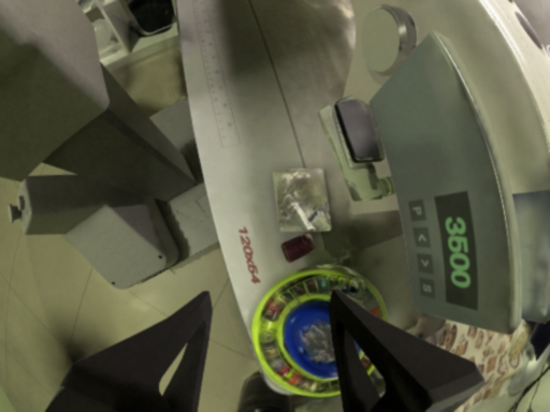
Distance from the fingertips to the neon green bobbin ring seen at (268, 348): 146 millimeters.
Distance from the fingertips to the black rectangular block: 98 millimeters.
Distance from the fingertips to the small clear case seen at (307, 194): 151 millimeters.
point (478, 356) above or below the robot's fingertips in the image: Below.
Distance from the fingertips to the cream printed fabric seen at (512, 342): 391 millimeters.
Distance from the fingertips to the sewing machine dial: 164 millimeters.
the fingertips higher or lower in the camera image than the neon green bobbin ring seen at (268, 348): Higher.
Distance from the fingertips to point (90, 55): 281 millimeters.
